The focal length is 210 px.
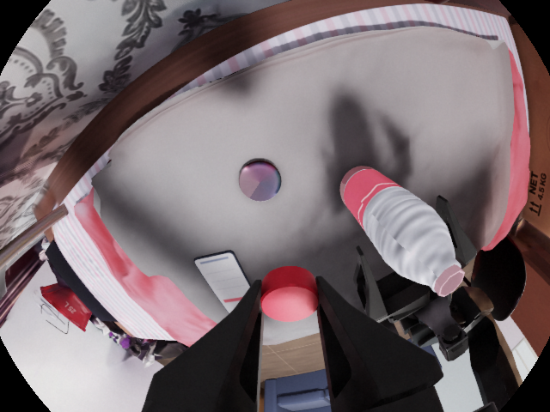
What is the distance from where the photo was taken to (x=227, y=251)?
1.028 feet

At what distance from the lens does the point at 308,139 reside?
0.250 metres

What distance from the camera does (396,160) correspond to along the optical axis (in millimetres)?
259

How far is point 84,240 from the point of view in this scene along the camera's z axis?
0.345 m

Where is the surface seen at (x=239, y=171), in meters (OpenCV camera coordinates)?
(-0.046, -0.045, 0.265)

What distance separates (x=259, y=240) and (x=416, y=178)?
26.1 cm

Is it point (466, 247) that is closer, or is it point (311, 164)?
point (466, 247)

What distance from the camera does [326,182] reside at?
27.3 cm

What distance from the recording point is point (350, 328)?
5.5 cm

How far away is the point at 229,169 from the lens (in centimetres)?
26.4

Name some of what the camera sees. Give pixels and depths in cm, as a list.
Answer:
- small round disc (260, 178): 26.0 cm
- phone (214, 270): 32.9 cm
- plastic water bottle (395, 209): 15.3 cm

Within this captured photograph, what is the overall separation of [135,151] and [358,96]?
0.312 metres

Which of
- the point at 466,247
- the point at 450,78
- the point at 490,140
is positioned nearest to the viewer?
the point at 466,247

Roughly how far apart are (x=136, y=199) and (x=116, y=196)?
44mm

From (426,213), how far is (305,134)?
0.552 feet

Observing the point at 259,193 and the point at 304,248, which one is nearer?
the point at 259,193

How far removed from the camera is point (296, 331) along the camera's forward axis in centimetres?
42.1

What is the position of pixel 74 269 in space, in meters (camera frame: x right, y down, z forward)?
(-0.576, 0.184, 0.385)
